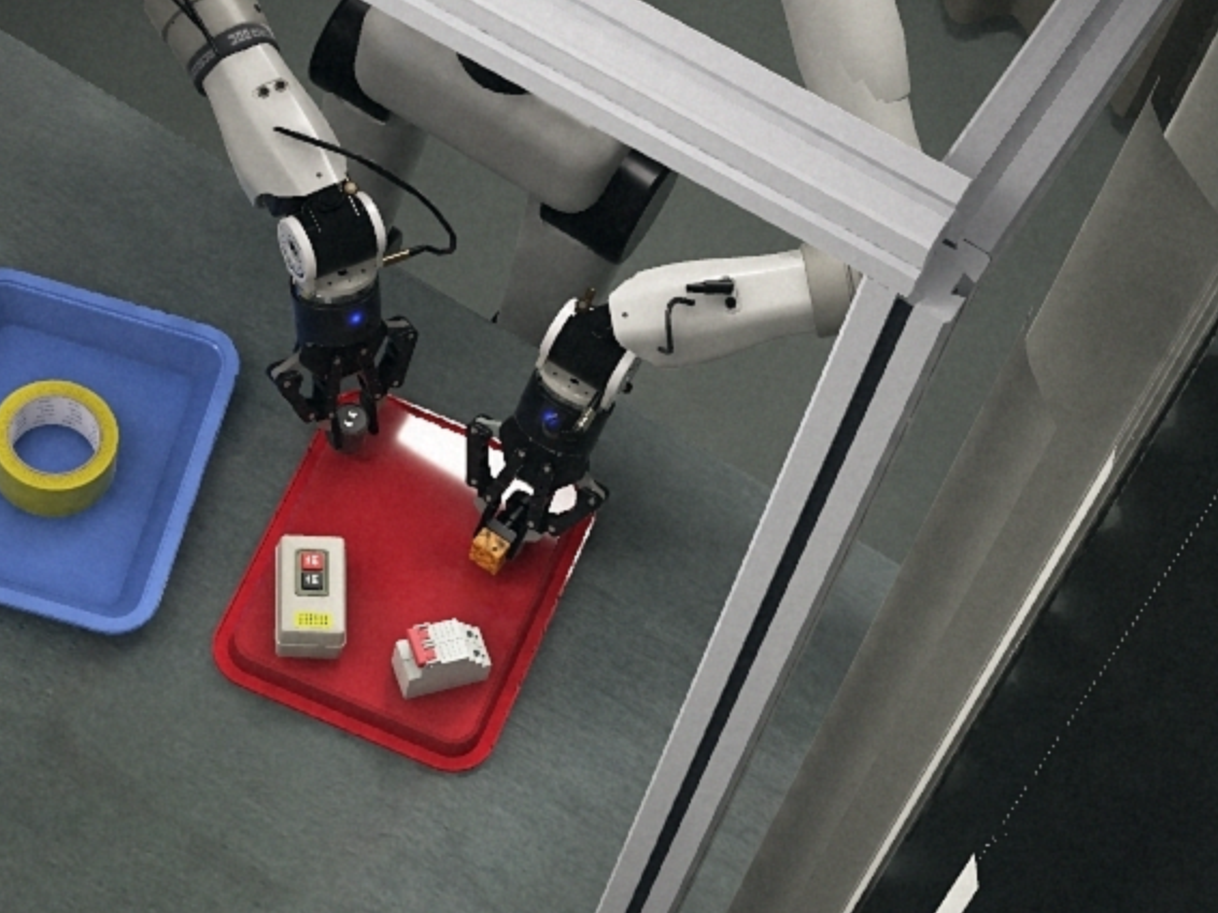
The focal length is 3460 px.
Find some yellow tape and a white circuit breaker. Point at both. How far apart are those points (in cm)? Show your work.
Yellow tape: pixel (22, 405), depth ≈ 300.9 cm
White circuit breaker: pixel (416, 675), depth ≈ 293.4 cm
Offset across the image ≈ 41.6 cm
Depth offset = 300.9 − 293.4 = 7.5 cm
Straight-line distance = √(offset across the image² + depth offset²) = √(41.6² + 7.5²) = 42.3 cm
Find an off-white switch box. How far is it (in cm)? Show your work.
Location: (304, 558)
Edges: (310, 536), (310, 656)
Apparent span = 656 − 536 = 120 px
Real span ≈ 10.3 cm
Distance from the camera = focal length × real span / apparent span = 3460 × 10.3 / 120 = 297.0 cm
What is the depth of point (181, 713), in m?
2.954
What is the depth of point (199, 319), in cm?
314.6
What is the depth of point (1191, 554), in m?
4.081
